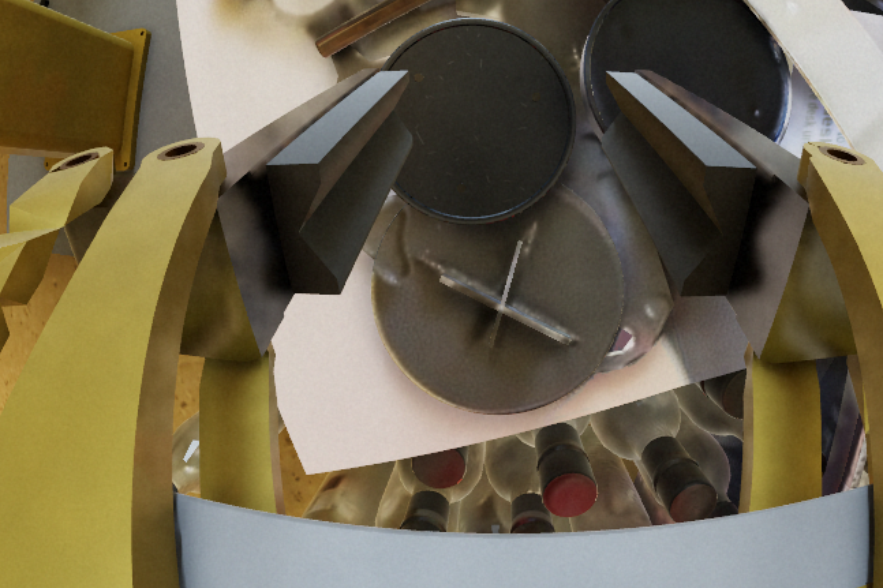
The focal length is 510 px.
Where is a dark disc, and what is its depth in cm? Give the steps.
Location: (505, 326)
Edges: (375, 321), (623, 285)
Size in pixels = sqrt((623 - 375)^2 + (321 - 285)^2) = 251 px
Actual size ≈ 9.8 cm
Depth = focal length * actual size / size in pixels = 510 * 9.8 / 251 = 19.9 cm
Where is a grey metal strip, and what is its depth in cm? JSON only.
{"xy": [860, 72], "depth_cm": 14.7}
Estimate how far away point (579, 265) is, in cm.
18.9
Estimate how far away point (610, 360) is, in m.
0.194
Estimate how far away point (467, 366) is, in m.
0.194
